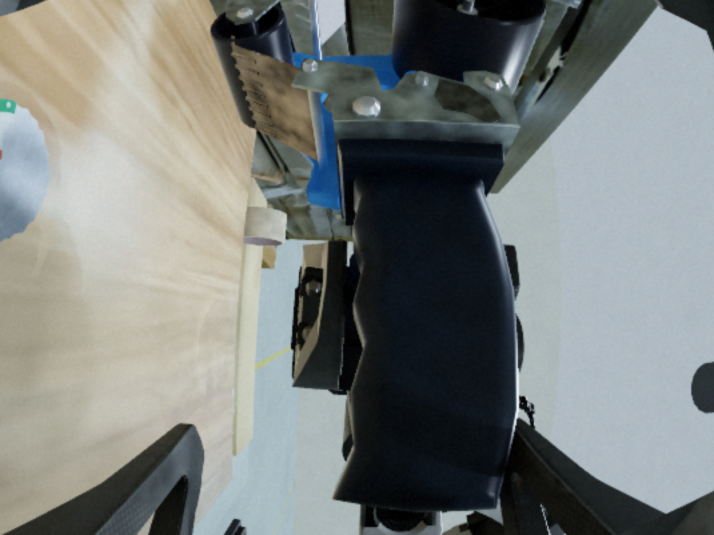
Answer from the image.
Camera distance of the beige tape roll at (256,226), in millimetres? Digits only.

574

Say the depth of point (505,519). Use millimetres. Digits only.

84

Quick one: depth of point (394,299), in millimetres? Digits only.

95

